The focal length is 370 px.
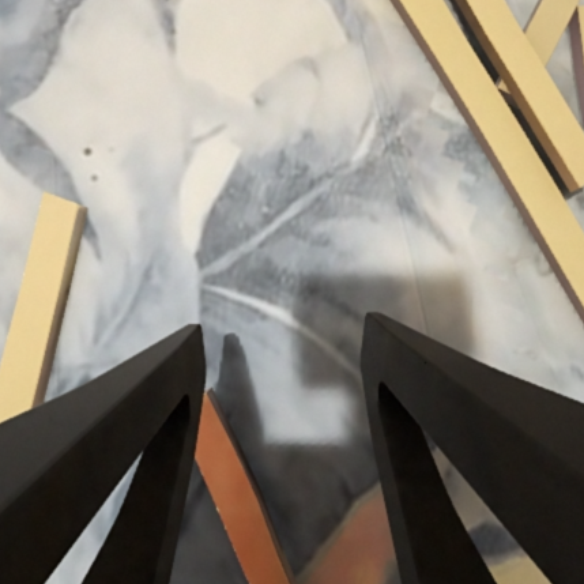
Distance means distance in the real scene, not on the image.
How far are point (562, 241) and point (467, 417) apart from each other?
9.1cm

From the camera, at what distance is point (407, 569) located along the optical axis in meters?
0.06

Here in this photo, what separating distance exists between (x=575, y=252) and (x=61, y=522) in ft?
0.41

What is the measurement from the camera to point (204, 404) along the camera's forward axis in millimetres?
102

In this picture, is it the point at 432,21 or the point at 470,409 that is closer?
the point at 470,409

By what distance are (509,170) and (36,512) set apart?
0.397 feet

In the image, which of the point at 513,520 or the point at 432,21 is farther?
the point at 432,21

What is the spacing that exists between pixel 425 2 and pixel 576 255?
0.274 ft

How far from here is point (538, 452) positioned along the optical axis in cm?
2.9

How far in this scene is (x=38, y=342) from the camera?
9.9 centimetres

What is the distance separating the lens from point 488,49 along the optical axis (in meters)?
0.10

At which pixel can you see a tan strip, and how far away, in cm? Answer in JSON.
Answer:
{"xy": [53, 223], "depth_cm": 9.8}

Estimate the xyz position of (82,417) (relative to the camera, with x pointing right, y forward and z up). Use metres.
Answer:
(-0.022, 0.038, -0.013)

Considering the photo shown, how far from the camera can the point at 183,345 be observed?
6.4 cm

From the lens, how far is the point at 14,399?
0.326ft

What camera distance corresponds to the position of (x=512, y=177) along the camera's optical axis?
0.339ft

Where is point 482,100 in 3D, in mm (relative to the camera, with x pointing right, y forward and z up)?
(54, 102, 55)

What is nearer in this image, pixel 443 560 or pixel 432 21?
pixel 443 560
